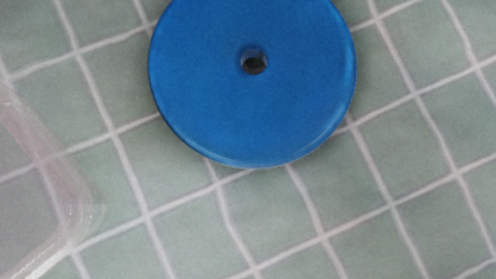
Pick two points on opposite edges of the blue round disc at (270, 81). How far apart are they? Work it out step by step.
Actual size ~ 10.5 cm
Endpoints: (148, 81), (355, 81)
Apparent size = 355 - 148 = 207 px
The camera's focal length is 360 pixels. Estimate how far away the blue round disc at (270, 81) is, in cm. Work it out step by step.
Depth = focal length * actual size / apparent size = 360 * 10.5 / 207 = 18.3 cm
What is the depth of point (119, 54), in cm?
19.7
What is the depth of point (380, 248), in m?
0.19
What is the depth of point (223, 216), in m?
0.19
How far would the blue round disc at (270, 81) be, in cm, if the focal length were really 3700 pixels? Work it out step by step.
Depth = focal length * actual size / apparent size = 3700 * 10.5 / 207 = 187.7 cm
